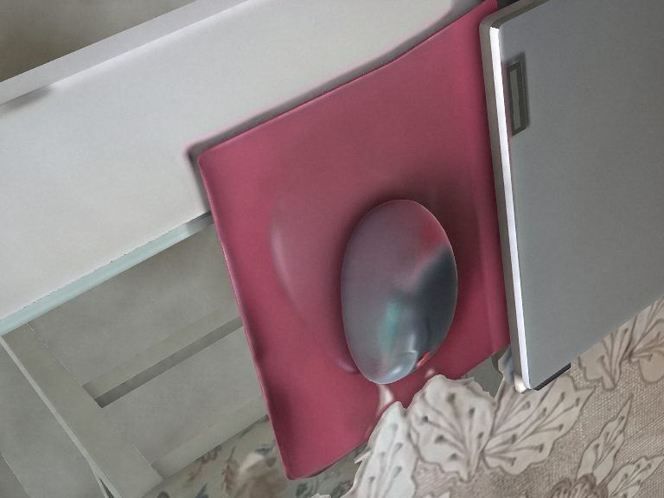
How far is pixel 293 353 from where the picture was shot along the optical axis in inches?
19.97

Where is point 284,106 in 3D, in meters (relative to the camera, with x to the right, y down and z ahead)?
(-0.022, -0.065, 0.449)

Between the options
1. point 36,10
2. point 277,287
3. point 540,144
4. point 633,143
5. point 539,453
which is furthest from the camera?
point 36,10

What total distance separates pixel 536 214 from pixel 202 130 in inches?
8.58

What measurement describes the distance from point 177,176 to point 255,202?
1.69 inches

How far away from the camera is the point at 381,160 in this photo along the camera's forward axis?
1.618 feet

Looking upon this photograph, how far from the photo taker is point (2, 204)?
1.268 ft

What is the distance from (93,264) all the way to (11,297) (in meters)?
0.04

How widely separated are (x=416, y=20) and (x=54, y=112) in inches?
7.29

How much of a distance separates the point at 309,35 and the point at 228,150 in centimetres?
6.4

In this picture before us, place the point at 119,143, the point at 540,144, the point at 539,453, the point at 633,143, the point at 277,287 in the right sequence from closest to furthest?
the point at 119,143, the point at 277,287, the point at 540,144, the point at 633,143, the point at 539,453

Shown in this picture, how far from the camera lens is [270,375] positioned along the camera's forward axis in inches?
19.82

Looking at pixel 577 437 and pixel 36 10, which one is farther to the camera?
pixel 36 10

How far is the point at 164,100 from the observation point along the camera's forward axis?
0.41 metres

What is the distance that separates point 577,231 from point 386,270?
0.526ft

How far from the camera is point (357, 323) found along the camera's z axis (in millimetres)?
500

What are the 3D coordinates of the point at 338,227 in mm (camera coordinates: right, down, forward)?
(3, -11, 493)

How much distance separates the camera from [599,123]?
1.836 ft

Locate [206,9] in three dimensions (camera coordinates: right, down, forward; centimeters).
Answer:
(-5.4, -10.2, 41.7)

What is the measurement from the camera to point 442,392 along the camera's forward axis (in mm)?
587

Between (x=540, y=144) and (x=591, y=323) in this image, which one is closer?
(x=540, y=144)

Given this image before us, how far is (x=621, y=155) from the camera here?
0.58 m
